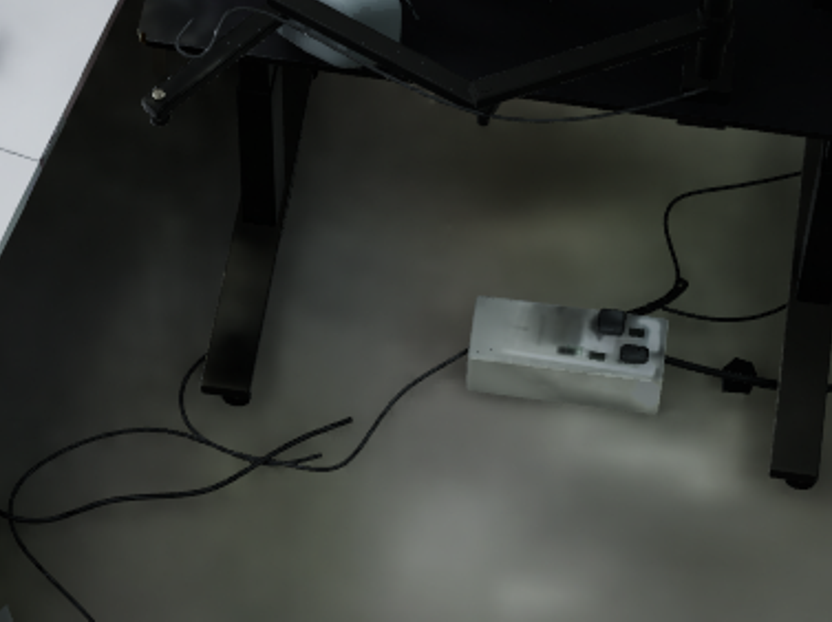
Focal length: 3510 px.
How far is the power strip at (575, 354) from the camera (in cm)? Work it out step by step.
True span ≈ 27.3 cm
Edge pixels: (470, 341), (663, 365)
Span in the image = √((663 - 470)² + (365 - 341)²) = 194 px
Depth = focal length · true span / span in the image = 3510 · 27.3 / 194 = 493.9 cm
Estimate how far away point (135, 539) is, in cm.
490.5
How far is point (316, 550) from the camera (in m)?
4.89
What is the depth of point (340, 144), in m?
5.29
